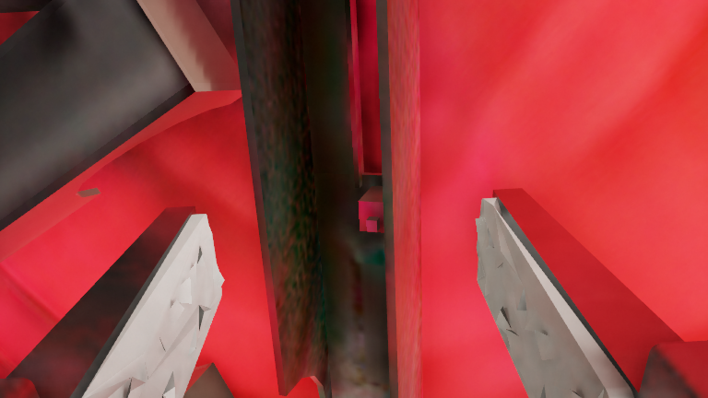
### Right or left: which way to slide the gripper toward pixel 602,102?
Easy: right.

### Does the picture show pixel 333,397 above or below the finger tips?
Pixel 333,397 appears below the finger tips in the picture.

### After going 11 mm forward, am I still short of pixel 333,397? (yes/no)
yes

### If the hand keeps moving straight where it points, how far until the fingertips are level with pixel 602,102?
Estimated 1.6 cm.

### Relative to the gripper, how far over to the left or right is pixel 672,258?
Just about 5.9 cm right.

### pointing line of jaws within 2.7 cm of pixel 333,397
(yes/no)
no

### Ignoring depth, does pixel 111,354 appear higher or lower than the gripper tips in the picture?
In the picture, pixel 111,354 appears lower than the gripper tips.

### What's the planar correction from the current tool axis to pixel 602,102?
Go 4.4 cm right and 1.9 cm up.

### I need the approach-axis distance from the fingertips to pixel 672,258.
Around 0.8 cm to go.

